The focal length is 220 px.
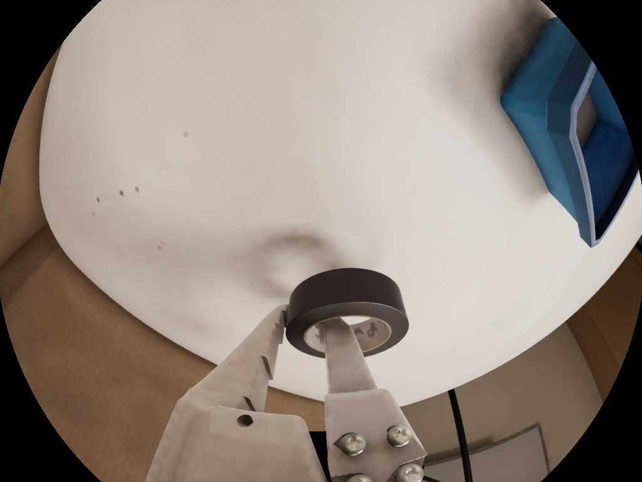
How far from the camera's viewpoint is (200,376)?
0.23 m

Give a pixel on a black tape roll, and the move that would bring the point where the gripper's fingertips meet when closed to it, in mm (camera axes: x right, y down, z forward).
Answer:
(334, 303), offset (5, -11, -30)

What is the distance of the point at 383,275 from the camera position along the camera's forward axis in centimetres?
9.7

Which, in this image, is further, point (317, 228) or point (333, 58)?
point (317, 228)

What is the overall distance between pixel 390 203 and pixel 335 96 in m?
0.06

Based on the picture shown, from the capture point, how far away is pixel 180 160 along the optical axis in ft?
0.33

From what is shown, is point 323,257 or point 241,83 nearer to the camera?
point 241,83

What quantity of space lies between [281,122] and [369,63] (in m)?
0.05

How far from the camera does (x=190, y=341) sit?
22.2 centimetres

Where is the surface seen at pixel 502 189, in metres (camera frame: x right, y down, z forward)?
(0.114, -0.032, 0.106)

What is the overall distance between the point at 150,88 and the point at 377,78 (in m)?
0.12

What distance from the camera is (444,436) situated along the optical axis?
3.088ft

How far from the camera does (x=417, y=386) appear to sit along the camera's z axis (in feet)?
1.04

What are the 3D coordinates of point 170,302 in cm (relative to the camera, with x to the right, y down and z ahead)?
(-14.5, 5.9, 17.6)

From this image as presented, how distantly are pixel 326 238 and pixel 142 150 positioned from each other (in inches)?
4.90

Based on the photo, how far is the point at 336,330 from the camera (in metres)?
0.09

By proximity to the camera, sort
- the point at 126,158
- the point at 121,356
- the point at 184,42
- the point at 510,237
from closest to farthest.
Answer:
the point at 184,42 → the point at 126,158 → the point at 510,237 → the point at 121,356

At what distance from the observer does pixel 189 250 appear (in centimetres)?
13.7
